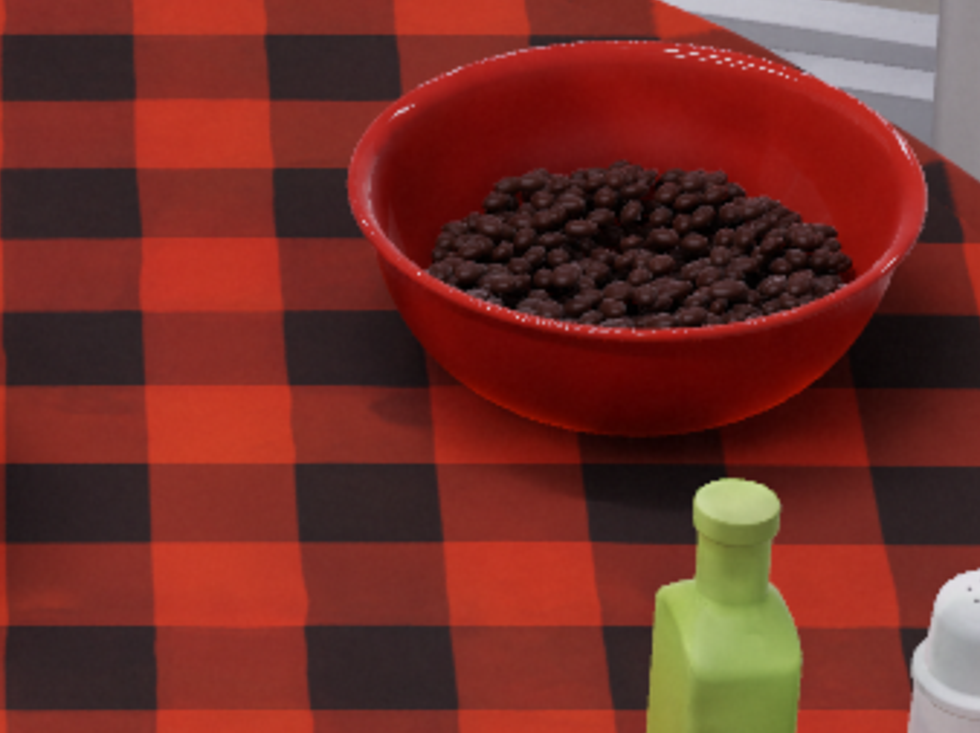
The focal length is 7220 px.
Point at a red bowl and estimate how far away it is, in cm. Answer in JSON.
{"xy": [468, 137], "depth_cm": 208.8}
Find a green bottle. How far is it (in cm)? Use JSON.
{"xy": [732, 673], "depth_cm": 179.4}
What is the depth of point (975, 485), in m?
2.02
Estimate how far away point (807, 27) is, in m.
3.60
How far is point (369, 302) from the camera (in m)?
2.08
